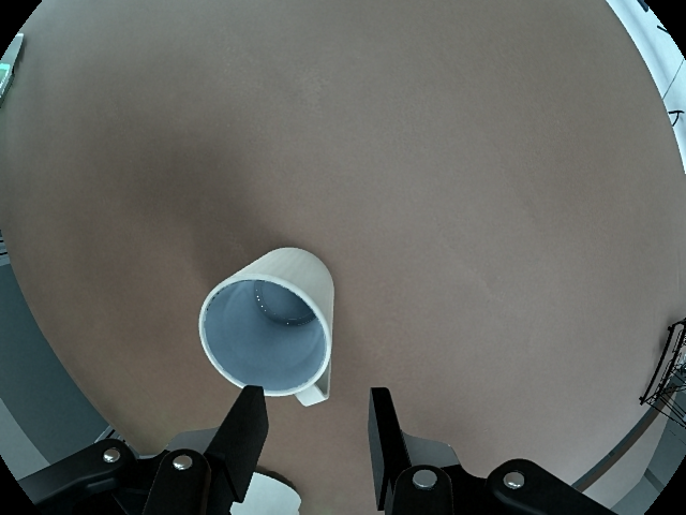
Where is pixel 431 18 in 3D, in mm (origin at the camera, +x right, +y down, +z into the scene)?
(91, -246, 194)

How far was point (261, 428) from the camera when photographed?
0.077 metres

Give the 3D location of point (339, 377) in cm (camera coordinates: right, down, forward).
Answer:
(-0.4, 12.5, 26.6)

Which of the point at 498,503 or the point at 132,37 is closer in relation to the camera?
the point at 498,503

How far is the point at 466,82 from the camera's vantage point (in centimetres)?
20.9

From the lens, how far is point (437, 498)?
0.035m

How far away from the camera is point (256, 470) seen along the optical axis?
0.994 ft

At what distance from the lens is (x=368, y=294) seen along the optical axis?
249mm

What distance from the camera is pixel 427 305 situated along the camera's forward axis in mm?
251

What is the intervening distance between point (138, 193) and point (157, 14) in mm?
238

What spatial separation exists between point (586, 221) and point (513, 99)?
0.170 meters

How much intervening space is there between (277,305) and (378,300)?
94 mm

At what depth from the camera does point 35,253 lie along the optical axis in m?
0.239

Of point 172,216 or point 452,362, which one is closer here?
point 172,216

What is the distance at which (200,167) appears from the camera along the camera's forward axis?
22.5 centimetres

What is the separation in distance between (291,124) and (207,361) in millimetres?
260
